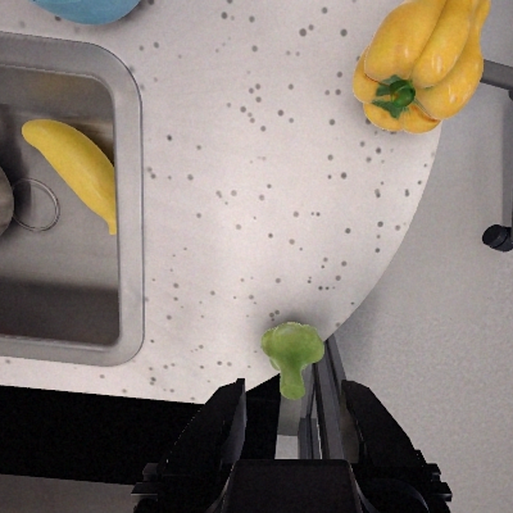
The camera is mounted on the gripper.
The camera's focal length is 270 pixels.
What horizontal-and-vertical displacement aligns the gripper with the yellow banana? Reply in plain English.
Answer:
144 mm left and 111 mm up.
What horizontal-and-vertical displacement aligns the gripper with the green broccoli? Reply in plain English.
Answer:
3 mm right and 16 mm up.
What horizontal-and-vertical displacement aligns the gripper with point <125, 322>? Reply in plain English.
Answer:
109 mm left and 17 mm up.
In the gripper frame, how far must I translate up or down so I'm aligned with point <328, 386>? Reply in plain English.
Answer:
Shift 160 mm down.
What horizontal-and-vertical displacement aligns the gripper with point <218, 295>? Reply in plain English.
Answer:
48 mm left and 34 mm up.
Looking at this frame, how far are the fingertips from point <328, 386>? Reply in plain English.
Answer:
The fingertips are 270 mm from point <328, 386>.
